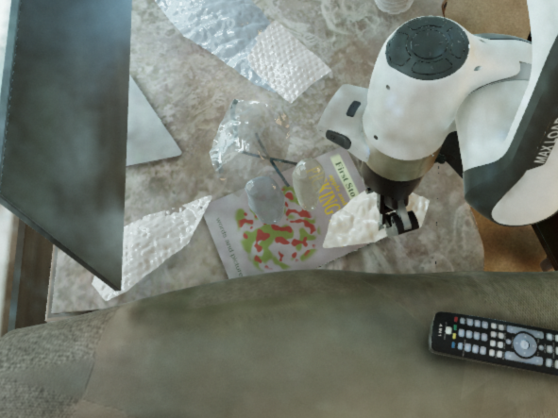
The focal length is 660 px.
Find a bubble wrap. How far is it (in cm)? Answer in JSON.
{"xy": [154, 232], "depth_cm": 93.4}
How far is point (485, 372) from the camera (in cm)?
72.6
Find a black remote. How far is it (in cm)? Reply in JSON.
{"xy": [543, 357], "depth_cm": 70.9}
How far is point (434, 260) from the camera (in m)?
0.926
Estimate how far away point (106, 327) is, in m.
0.778
